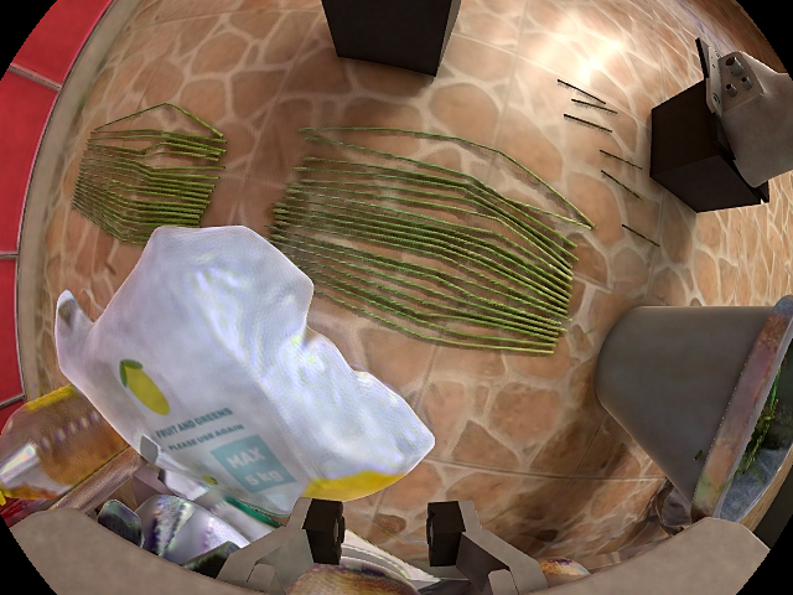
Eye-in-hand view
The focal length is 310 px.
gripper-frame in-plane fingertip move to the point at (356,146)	0.045 meters left, 0.237 meters up.
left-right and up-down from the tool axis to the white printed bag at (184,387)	0.181 meters left, 0.014 meters down.
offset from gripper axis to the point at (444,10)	0.051 meters right, 0.346 meters up.
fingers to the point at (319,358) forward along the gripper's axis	0.208 meters.
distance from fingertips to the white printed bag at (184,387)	0.222 meters.
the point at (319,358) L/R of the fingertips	Left.
